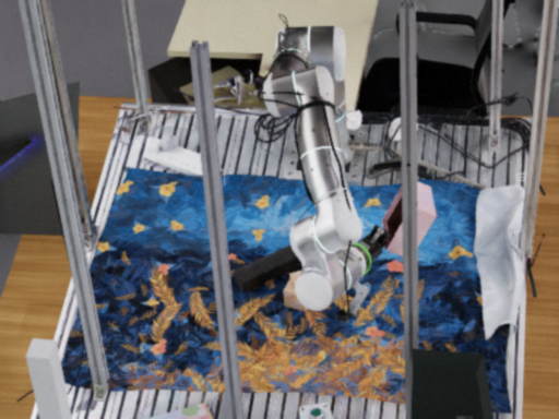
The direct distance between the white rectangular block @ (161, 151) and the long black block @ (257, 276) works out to 0.6 m.
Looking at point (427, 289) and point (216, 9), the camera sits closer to point (427, 289).
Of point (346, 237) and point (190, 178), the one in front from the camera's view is point (346, 237).
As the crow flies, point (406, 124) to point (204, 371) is 1.1 m.
